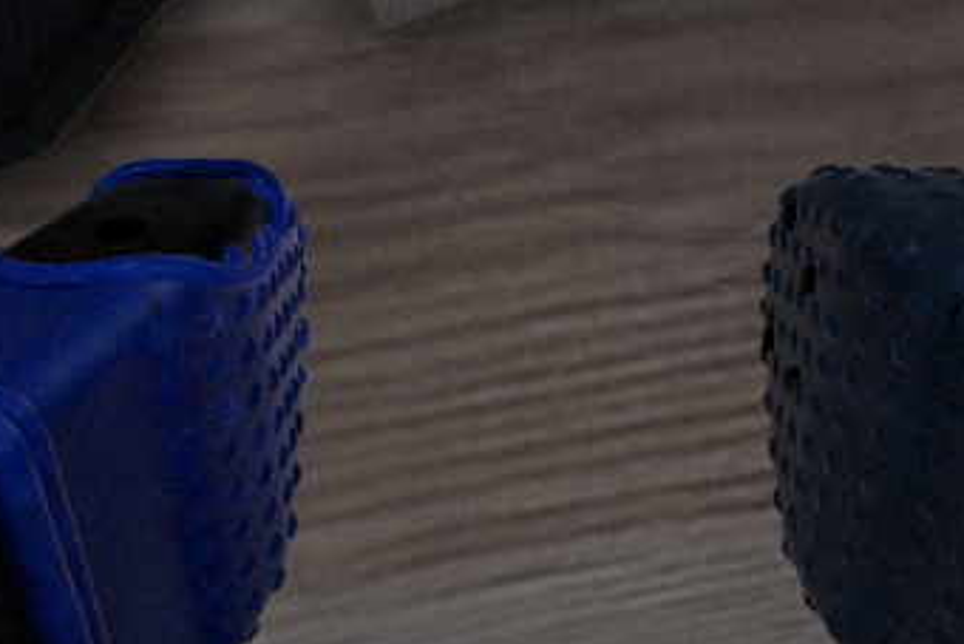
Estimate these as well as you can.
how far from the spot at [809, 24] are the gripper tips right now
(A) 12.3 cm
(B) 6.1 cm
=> A
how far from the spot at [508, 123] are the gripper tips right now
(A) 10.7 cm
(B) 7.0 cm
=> A
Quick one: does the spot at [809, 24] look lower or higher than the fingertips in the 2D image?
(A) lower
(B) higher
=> B
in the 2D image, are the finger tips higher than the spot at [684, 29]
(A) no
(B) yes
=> A
